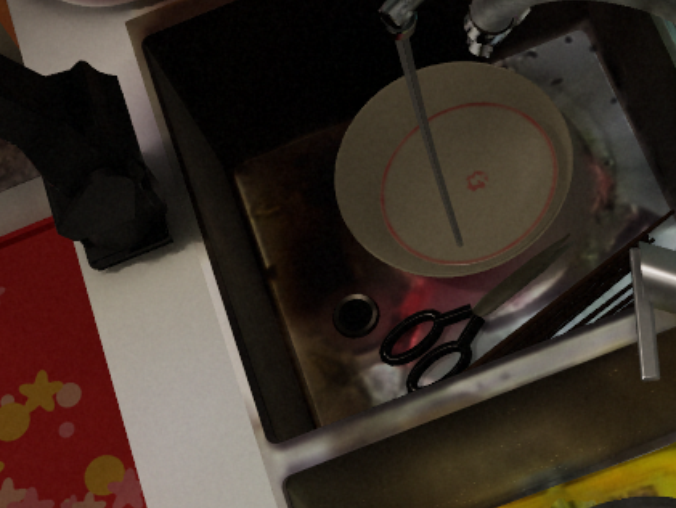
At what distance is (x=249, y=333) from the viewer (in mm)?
1156

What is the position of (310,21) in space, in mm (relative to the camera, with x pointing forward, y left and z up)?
(1293, 22, 191)

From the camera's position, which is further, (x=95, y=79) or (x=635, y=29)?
(x=635, y=29)

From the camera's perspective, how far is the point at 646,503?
111.6 cm

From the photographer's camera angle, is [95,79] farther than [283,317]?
No

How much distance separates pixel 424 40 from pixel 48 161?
0.44 meters

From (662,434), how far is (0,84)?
0.58 meters

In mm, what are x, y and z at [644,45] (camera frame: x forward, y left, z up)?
(1210, -240, 162)

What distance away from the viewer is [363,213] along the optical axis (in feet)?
4.33

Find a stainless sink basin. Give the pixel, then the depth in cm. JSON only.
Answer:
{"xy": [498, 465], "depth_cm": 116.3}

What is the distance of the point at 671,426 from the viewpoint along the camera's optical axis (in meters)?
1.20

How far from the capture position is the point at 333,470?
1077 mm

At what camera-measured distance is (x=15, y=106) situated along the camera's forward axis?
986mm

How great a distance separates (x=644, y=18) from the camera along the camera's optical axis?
1177 millimetres

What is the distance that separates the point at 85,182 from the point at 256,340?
201 mm

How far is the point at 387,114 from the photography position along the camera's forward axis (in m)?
1.35

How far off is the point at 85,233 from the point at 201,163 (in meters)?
0.21
